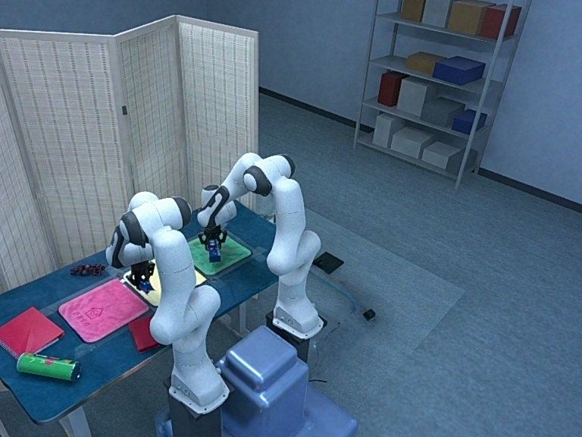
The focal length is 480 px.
The flat black slab at (333, 262) lies at roughly 11.5 ft from the camera.
Relative to the camera, the red spiral notebook at (29, 331) sits at a depth of 6.1 ft.
When the pink towel at (93, 303) and the green chips can at (30, 361) are compared by distance to the camera, the closer is the green chips can.
The range from the camera to pixel (225, 77) is 8.0 ft.
In this image, the depth of pixel (190, 292) is roughly 4.8 ft.
Seen from the camera, pixel (91, 128) lies at a depth of 7.4 ft.
